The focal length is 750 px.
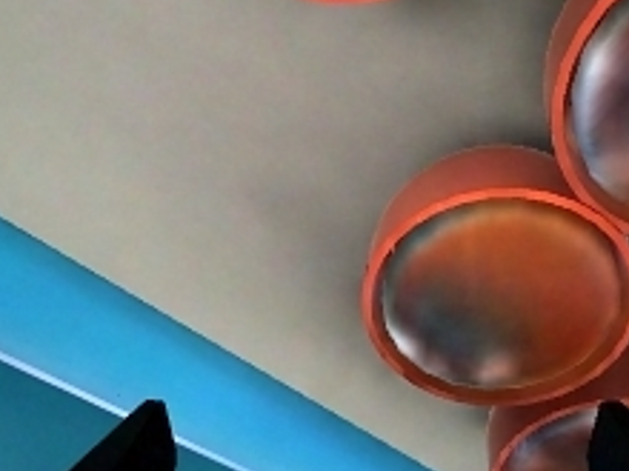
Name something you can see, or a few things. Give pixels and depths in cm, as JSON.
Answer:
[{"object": "orange hemispherical shell", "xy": [510, 264], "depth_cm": 14.1}]

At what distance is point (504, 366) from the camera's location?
156 mm

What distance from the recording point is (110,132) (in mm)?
177

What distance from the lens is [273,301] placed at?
197 millimetres

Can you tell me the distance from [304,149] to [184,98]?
0.094ft

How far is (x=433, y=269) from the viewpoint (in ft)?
0.474

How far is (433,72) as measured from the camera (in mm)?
160

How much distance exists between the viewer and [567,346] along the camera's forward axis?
151 mm

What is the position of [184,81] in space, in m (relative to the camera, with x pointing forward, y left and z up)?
(0.169, 0.027, 0.033)

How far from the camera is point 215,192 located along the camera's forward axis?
0.182m

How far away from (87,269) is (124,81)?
5.7 centimetres

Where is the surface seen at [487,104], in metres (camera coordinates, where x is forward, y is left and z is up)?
(0.162, -0.038, 0.028)

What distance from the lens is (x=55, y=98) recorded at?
0.175m
